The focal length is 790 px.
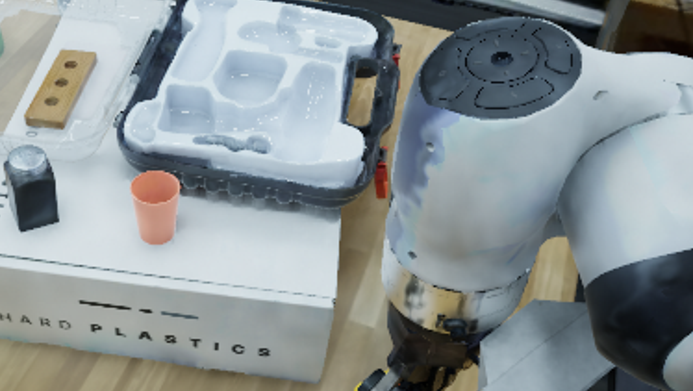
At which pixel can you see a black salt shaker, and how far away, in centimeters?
[28, 202], 61.2 centimeters

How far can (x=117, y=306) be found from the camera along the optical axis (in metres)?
0.635

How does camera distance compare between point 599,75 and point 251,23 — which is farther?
point 251,23

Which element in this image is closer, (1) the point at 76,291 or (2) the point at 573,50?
(2) the point at 573,50

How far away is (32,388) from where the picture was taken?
0.650m

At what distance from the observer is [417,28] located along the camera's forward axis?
45.02 inches

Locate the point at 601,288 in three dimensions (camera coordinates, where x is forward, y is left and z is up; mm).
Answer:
(385, -115, -43)

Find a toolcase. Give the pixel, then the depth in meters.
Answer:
(97, 8), 0.874 meters

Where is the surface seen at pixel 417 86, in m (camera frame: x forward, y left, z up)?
(0.397, -0.033, 0.053)

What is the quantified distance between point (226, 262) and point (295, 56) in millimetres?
237

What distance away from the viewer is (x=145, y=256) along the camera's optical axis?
634 mm

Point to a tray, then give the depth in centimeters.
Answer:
(236, 93), 77.1 centimeters

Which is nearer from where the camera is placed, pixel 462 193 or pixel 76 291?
pixel 462 193

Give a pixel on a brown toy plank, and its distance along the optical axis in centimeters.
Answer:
(63,80), 76.3 centimeters

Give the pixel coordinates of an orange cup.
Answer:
(156, 223)

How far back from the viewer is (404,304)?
0.489 metres

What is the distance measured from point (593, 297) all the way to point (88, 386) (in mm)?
451

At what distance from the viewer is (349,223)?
85.3 centimetres

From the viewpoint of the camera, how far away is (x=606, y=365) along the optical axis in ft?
1.595

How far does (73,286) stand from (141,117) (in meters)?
0.164

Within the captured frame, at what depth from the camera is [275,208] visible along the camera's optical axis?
69.5 centimetres

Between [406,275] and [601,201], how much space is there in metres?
0.117
